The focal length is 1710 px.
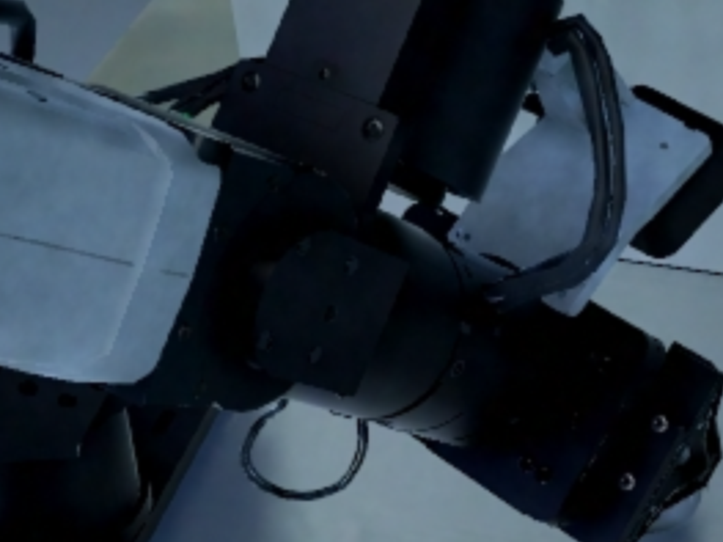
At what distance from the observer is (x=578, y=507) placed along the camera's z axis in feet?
1.668

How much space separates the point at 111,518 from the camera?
64.3cm

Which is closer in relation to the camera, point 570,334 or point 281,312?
point 281,312

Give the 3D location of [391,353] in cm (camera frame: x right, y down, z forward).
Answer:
(0.8, 2.1, 44.6)

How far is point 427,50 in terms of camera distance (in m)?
0.428

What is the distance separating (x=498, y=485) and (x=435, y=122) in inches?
5.11

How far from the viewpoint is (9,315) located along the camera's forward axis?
1.059 ft

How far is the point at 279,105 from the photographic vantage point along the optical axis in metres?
0.431

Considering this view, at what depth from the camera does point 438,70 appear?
0.435m

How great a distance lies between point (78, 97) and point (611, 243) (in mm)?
173

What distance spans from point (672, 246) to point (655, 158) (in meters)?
0.029

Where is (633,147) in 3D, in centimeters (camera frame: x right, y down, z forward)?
(8.2, -3.8, 51.6)

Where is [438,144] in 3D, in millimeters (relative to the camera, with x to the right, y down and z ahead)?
(20, -32, 438)

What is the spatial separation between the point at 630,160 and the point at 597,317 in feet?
0.159

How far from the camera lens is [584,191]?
0.512 m

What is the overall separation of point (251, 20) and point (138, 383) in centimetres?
43.0

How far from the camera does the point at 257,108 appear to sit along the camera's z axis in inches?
17.07

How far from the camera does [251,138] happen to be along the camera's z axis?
433mm
